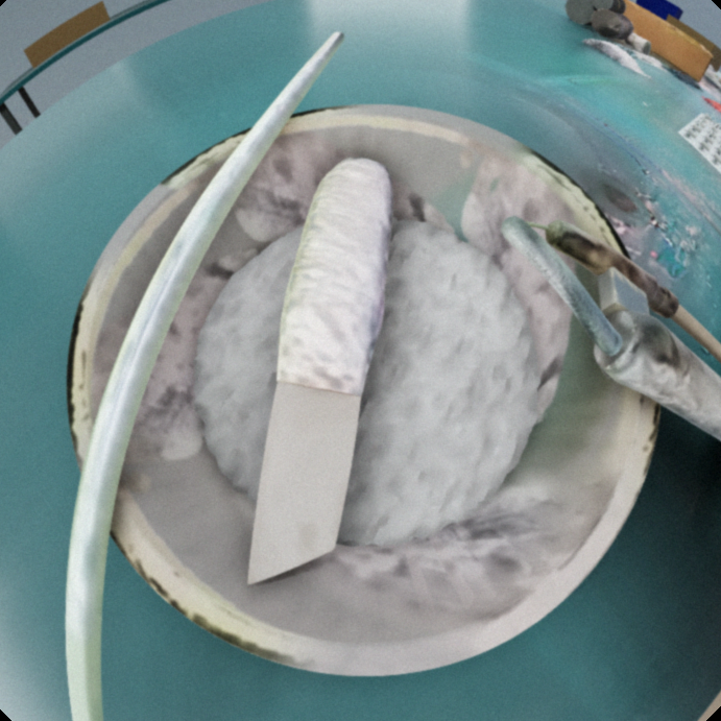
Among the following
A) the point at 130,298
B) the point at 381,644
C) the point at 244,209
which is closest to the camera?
the point at 381,644

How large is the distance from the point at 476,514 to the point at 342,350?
5.1cm

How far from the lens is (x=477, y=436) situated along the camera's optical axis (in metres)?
0.082

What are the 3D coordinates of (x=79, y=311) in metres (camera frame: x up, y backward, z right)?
(0.012, -0.063, -0.067)

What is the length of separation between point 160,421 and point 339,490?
0.154ft

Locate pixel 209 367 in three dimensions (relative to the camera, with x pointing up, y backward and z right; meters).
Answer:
(-0.002, -0.091, -0.042)

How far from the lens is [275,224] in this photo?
4.06 inches

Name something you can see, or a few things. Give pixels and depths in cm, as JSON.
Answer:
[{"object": "grey soldering gun", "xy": [639, 338], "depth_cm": 4.2}, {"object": "white rectangular panel", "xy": [680, 134], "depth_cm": 16.9}, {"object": "long white stick", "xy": [150, 325], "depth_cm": 5.3}, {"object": "knife", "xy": [315, 320], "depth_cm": 6.8}]

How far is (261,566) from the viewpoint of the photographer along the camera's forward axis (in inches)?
2.09

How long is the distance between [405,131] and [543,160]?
4.1cm

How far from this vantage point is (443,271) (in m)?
0.098

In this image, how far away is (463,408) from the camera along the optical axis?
3.32 inches

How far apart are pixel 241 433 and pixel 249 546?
1.17 inches

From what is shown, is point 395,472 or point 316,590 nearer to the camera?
point 316,590

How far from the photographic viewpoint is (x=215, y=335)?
0.093 m

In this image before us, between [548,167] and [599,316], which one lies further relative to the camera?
[548,167]

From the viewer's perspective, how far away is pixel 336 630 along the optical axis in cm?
4.5

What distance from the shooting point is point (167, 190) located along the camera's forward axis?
0.247 ft
